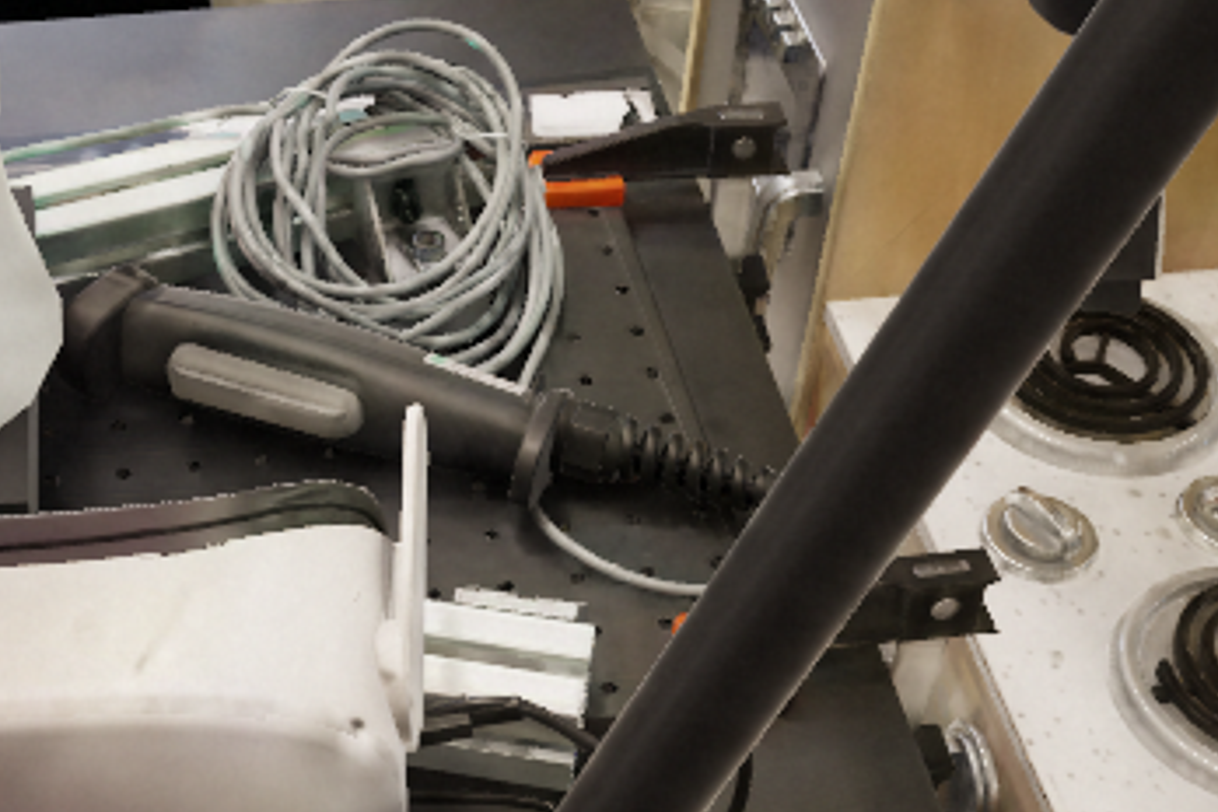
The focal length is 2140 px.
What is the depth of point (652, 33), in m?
1.94
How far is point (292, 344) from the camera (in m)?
0.75
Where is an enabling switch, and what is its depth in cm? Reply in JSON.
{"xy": [225, 369], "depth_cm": 75.6}
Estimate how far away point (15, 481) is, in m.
0.69
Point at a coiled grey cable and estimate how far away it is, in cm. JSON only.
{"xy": [344, 71], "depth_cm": 81.9}
